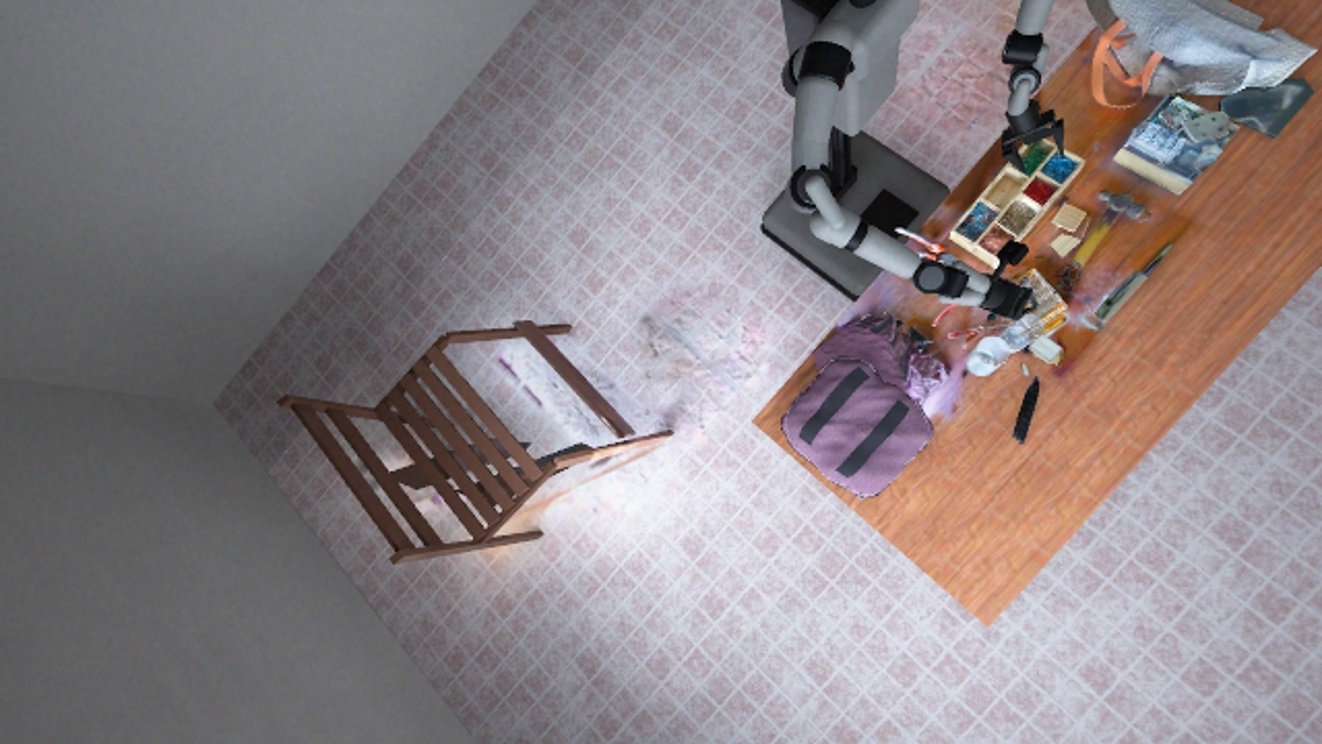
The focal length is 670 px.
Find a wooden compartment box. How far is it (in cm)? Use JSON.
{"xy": [994, 195], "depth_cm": 166.6}
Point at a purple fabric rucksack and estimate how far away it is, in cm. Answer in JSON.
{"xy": [862, 428], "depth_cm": 153.9}
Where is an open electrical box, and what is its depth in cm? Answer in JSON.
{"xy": [1172, 120], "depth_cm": 153.2}
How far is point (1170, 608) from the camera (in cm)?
207.5
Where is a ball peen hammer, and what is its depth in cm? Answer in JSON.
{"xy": [1110, 215], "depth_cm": 158.0}
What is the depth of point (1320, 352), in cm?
207.3
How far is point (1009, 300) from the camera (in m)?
1.327
